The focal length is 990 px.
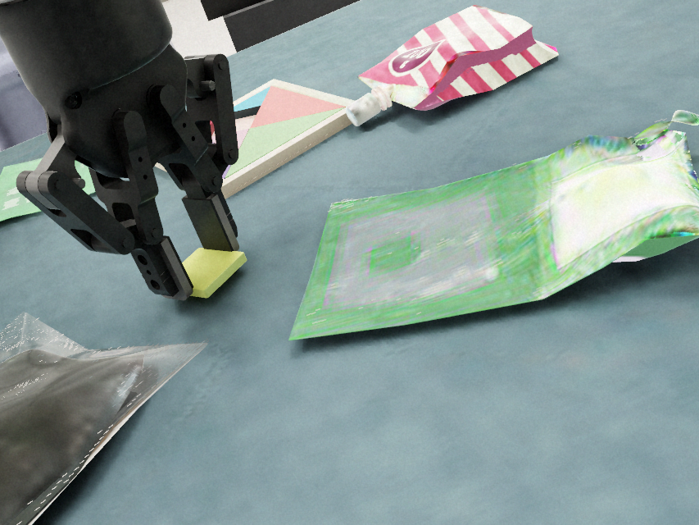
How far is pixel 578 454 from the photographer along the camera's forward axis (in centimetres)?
35.8

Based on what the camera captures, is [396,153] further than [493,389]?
Yes

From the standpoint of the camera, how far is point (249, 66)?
828mm

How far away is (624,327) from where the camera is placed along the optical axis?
40.9cm

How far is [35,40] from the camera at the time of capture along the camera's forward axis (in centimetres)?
44.0

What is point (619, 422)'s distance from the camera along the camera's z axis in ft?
1.198

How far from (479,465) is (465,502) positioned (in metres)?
0.018

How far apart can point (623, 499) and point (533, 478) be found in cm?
3.4

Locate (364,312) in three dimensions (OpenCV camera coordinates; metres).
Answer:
(0.007, 0.024, 0.469)

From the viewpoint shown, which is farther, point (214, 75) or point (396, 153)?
point (396, 153)

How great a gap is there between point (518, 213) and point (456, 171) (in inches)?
3.09

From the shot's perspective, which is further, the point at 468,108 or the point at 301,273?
the point at 468,108

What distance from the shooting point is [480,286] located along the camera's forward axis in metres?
0.460

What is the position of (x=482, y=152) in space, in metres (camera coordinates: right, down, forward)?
(0.078, -0.064, 0.576)

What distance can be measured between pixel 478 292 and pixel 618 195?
78 mm

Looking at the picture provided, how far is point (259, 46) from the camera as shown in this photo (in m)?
0.868

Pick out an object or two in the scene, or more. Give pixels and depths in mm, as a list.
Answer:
- black bag (41, 409): 444 mm
- red striped pouch (460, 68): 634 mm
- wooden tangram board (252, 174): 636 mm

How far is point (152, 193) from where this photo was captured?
19.34 inches
